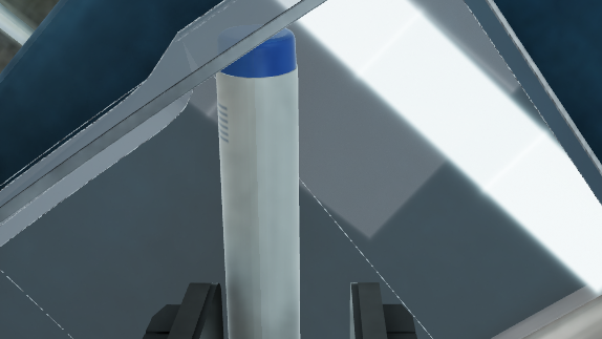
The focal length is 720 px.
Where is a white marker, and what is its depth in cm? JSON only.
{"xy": [262, 316], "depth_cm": 16.9}
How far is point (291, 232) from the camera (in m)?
0.166
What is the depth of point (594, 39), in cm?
17.8
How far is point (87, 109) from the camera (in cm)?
17.8
